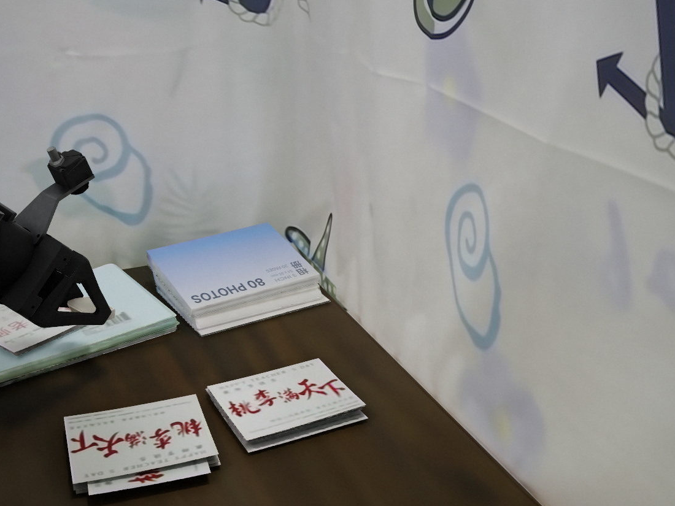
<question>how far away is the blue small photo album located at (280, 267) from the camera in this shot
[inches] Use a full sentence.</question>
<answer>The z-distance from the camera to the blue small photo album located at (280, 267) is 39.2 in.</answer>
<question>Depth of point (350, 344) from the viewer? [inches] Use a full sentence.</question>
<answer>Point (350, 344) has a depth from the camera of 35.5 in.</answer>
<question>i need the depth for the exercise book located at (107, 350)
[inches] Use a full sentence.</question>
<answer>From where the picture was taken, the exercise book located at (107, 350) is about 34.5 in away.</answer>
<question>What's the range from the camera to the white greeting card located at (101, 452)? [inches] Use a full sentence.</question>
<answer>The estimated depth of the white greeting card located at (101, 452) from the camera is 28.1 in.</answer>
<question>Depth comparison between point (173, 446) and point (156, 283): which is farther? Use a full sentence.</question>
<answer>From the camera's viewpoint, the farther of point (173, 446) and point (156, 283) is point (156, 283).</answer>
